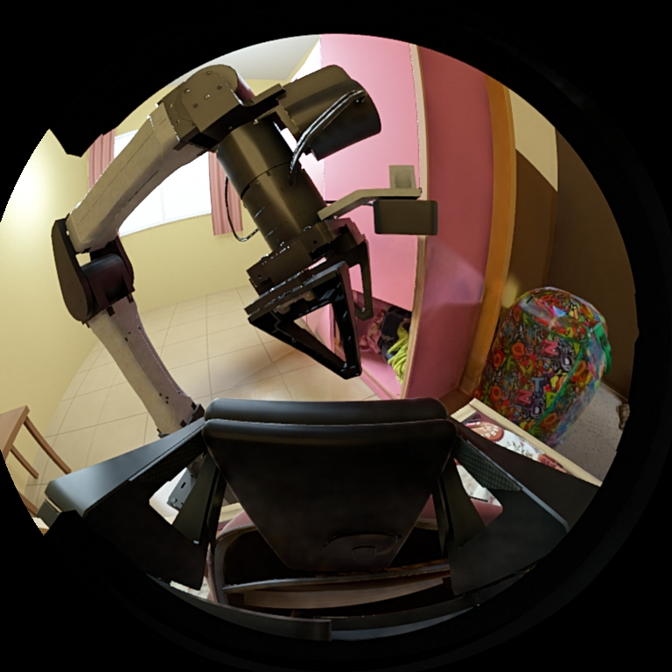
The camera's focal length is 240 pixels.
sensor-to-spot at pixel column 243, row 111 distance: 0.12 m
farther target (the spot at pixel column 466, row 197, the spot at pixel column 284, row 275): the spot at pixel column 466, row 197
closer to viewer the colourful patterned bag near column 567, row 353 vs the spot at pixel column 319, row 173: the colourful patterned bag near column 567, row 353
